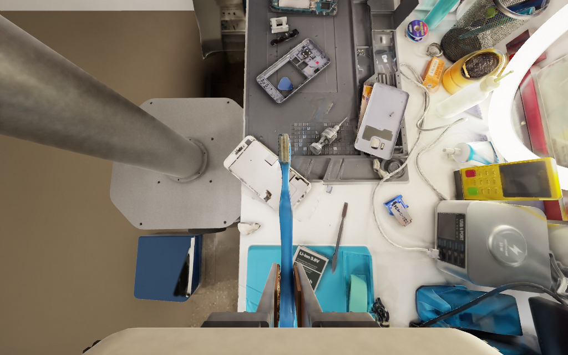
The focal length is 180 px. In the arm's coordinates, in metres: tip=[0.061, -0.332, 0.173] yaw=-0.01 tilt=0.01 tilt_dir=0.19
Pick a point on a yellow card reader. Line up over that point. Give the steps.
Yellow card reader: pixel (507, 178)
Where the gripper would land: (284, 239)
Error right in the picture ≈ 0.348 m
Error up in the picture ≈ 0.101 m
Picture right, in the arm's axes = (cos(yaw), sin(yaw)) = (cos(-0.01), sin(-0.01)) = (1.000, -0.010)
Picture up, in the arm's axes = (-sin(yaw), cos(yaw)) = (0.010, 1.000)
Move = error right × picture right + error up × picture up = 0.348 × (1.000, -0.010) + 0.101 × (0.010, 1.000) = (0.349, 0.098) m
Target = tip + move = (0.061, -0.332) + (0.349, 0.098) = (0.410, -0.234) m
Length of the move = √(0.349² + 0.098²) = 0.362 m
Lined up before the move (within 0.02 m)? 0.362 ≥ 0.02, so no
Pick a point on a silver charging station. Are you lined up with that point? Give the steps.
Silver charging station: pixel (496, 259)
Where the gripper would land: (284, 239)
Error right in the picture ≈ 0.310 m
Error up in the picture ≈ -0.019 m
Picture right, in the arm's axes = (cos(yaw), sin(yaw)) = (cos(-0.01), sin(-0.01)) = (1.000, -0.010)
Picture up, in the arm's axes = (-sin(yaw), cos(yaw)) = (0.010, 1.000)
Move = error right × picture right + error up × picture up = 0.310 × (1.000, -0.010) + (-0.019) × (0.010, 1.000) = (0.310, -0.022) m
Target = tip + move = (0.061, -0.332) + (0.310, -0.022) = (0.371, -0.354) m
Length of the move = √(0.310² + (-0.022)²) = 0.311 m
Lined up (within 0.02 m)? 0.311 ≥ 0.02, so no
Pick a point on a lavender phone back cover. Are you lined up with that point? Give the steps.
Lavender phone back cover: pixel (388, 99)
Where the gripper would land: (284, 239)
Error right in the picture ≈ 0.201 m
Error up in the picture ≈ 0.262 m
Picture right, in the arm's axes = (cos(yaw), sin(yaw)) = (cos(-0.01), sin(-0.01)) = (1.000, -0.010)
Picture up, in the arm's axes = (-sin(yaw), cos(yaw)) = (0.010, 1.000)
Move = error right × picture right + error up × picture up = 0.201 × (1.000, -0.010) + 0.262 × (0.010, 1.000) = (0.204, 0.260) m
Target = tip + move = (0.061, -0.332) + (0.204, 0.260) = (0.265, -0.072) m
Length of the move = √(0.204² + 0.260²) = 0.330 m
Lined up (within 0.02 m)? 0.330 ≥ 0.02, so no
